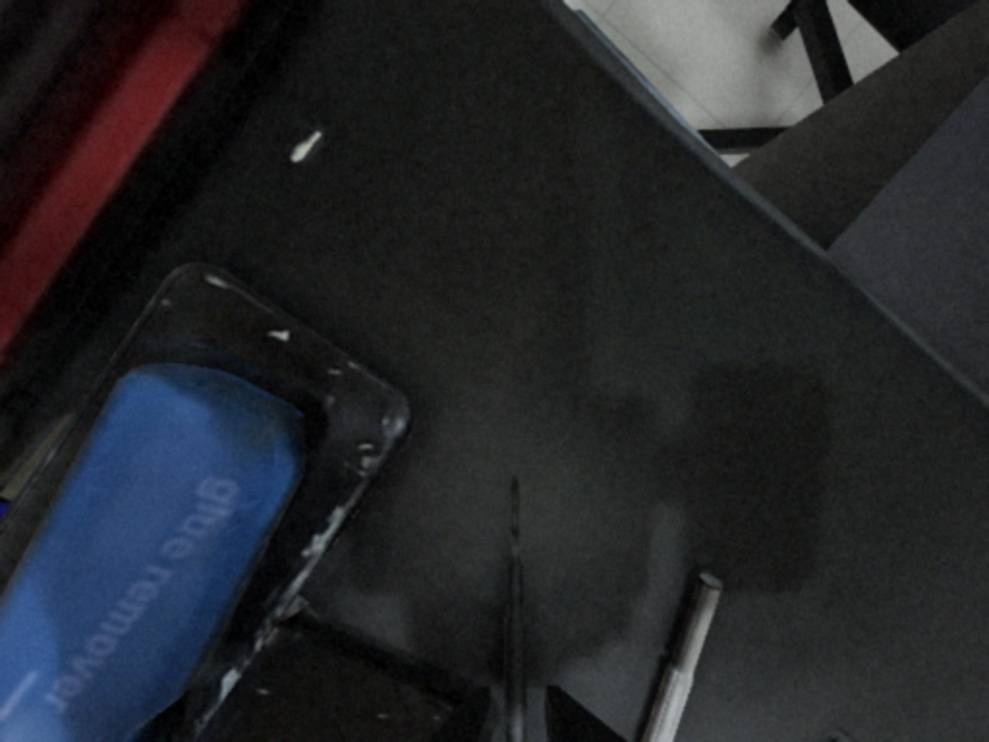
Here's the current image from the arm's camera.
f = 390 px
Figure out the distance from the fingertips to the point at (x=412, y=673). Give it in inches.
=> approx. 1.4 in
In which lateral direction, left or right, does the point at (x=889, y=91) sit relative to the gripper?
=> right
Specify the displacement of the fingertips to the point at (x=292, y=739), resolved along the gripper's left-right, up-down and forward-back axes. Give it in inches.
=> left: 2.8 in; down: 0.7 in; forward: 0.2 in
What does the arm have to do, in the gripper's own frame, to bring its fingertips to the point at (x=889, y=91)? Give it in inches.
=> right: 5.8 in; up: 8.3 in; forward: 0.8 in
